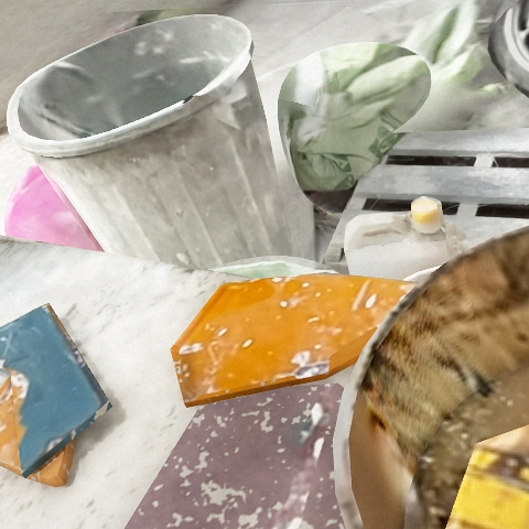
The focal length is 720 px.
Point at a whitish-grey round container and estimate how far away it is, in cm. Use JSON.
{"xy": [115, 139], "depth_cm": 116.6}
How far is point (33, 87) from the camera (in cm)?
145.5
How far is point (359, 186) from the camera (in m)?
1.594
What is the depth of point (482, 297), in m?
0.288
